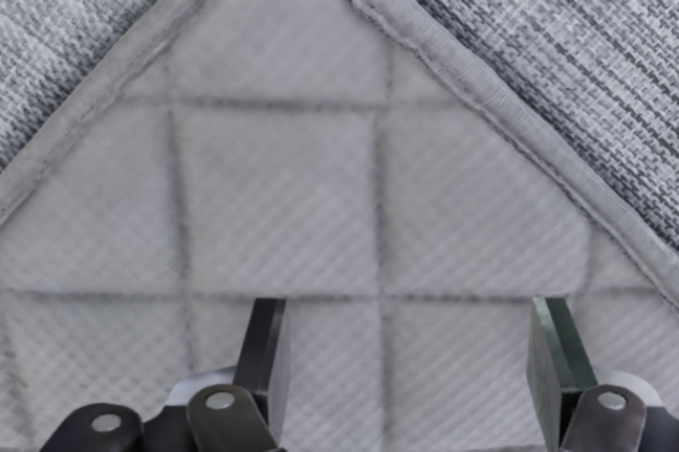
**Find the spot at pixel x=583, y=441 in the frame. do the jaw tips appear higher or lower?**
The jaw tips are higher in the frame.

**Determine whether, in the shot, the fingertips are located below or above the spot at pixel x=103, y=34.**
In the shot, the fingertips are below the spot at pixel x=103, y=34.

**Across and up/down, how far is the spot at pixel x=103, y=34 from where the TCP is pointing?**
Aiming the tool tip at the spot at pixel x=103, y=34 without moving forward requires 77 millimeters to the left and 57 millimeters up.

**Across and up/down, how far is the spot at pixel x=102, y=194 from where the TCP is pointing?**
Aiming the tool tip at the spot at pixel x=102, y=194 without moving forward requires 78 millimeters to the left and 19 millimeters up.

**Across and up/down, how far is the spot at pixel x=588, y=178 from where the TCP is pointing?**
Aiming the tool tip at the spot at pixel x=588, y=178 without moving forward requires 46 millimeters to the right and 24 millimeters up.

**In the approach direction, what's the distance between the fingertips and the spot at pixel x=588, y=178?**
Looking down the gripper's axis, the fingertips are behind the spot at pixel x=588, y=178 by 33 millimeters.

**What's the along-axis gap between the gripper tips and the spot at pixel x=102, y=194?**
The spot at pixel x=102, y=194 lies ahead of the gripper tips, along the gripper axis, by 34 millimeters.

